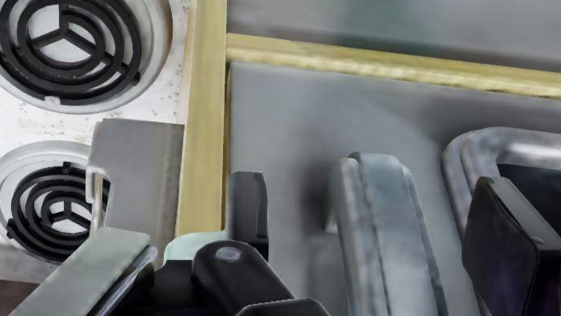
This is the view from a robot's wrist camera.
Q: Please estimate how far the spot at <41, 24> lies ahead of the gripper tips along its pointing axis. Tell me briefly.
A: Around 31.3 cm to go.
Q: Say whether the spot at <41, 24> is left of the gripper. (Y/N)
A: Y
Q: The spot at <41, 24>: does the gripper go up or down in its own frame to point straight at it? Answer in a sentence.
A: It's down in the gripper's frame.
